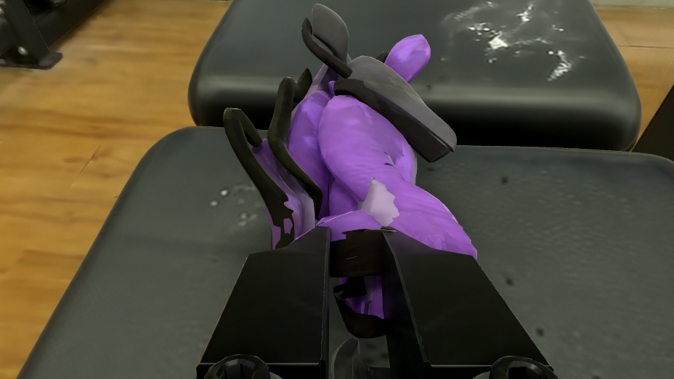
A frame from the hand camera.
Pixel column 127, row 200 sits 7 inches from the camera.
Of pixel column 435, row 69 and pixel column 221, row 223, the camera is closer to pixel column 221, row 223.
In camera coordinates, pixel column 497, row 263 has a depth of 6 inches.
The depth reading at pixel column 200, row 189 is 7 inches.
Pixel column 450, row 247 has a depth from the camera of 4 inches.
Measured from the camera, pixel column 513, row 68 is 9 inches away.
